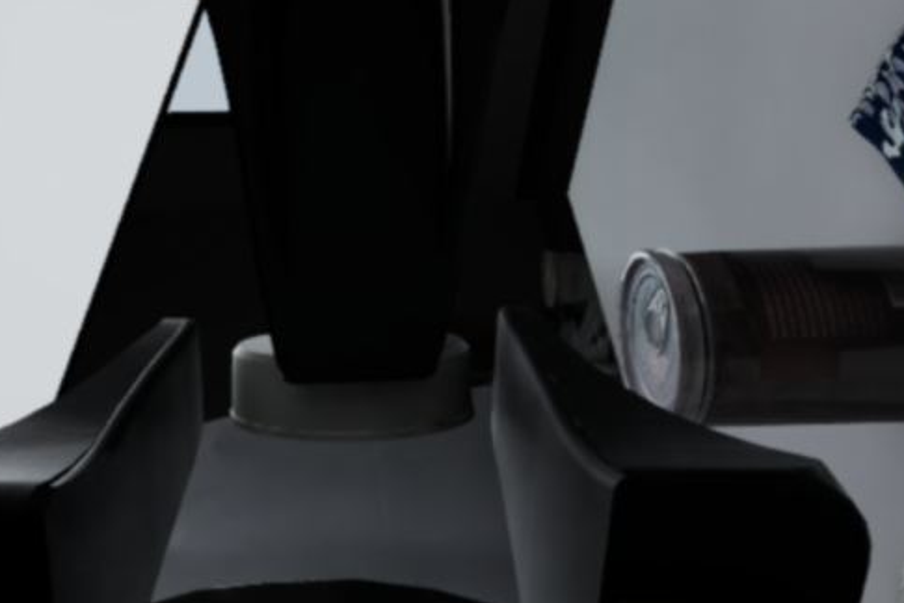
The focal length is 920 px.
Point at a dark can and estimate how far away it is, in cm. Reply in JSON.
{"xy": [864, 326], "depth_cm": 34.5}
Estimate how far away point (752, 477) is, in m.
0.08
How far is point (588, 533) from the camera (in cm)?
8.9
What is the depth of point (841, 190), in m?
0.44
